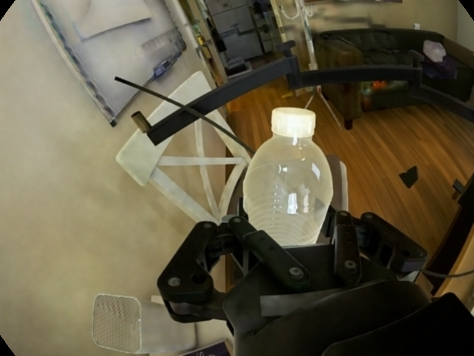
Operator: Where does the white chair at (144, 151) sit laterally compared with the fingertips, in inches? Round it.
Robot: 10 in to the left.
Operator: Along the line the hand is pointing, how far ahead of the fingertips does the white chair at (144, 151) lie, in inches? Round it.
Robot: 10 in.
